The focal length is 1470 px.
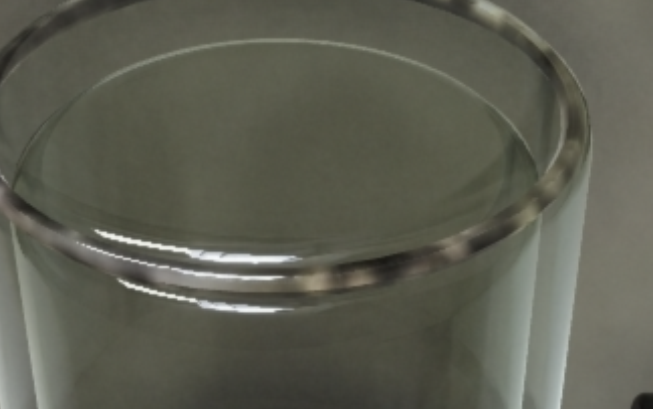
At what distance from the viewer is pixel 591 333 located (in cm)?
14.6

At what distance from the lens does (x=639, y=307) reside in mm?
143

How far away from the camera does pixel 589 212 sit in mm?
138

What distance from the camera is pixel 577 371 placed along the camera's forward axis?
149mm
